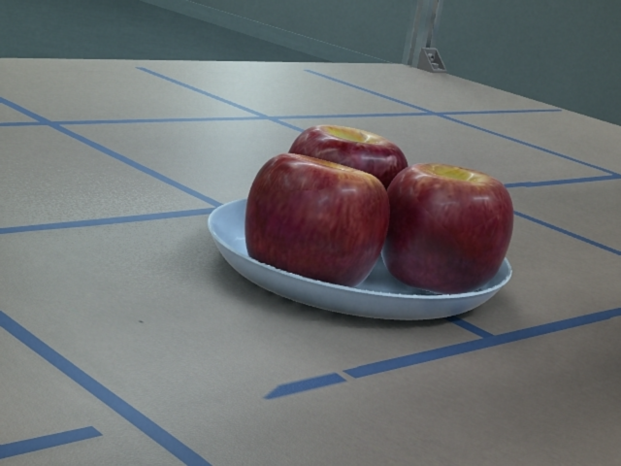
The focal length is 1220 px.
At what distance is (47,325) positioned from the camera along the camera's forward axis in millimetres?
598

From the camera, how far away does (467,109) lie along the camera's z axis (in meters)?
1.388

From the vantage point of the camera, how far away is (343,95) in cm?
134.7

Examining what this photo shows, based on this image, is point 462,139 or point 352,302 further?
point 462,139

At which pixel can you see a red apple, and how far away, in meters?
[470, 234], 0.692 meters

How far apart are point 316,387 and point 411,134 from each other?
0.651m

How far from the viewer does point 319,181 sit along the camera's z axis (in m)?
0.654

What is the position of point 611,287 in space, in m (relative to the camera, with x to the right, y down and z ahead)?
(0.199, 0.036, 0.808)

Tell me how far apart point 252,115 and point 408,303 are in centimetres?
54.2

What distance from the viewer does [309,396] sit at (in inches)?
22.28

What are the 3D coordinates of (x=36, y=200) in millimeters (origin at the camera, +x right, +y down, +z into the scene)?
(-178, -21, 793)

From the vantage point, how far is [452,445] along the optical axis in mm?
540

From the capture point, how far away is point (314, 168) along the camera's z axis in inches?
25.96

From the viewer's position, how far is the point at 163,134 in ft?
3.381

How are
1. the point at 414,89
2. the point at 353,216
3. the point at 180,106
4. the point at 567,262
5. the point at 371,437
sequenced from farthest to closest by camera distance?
the point at 414,89, the point at 180,106, the point at 567,262, the point at 353,216, the point at 371,437

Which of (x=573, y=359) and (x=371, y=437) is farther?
(x=573, y=359)

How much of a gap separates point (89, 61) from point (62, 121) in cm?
30.2

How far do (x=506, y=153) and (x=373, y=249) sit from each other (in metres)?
0.536
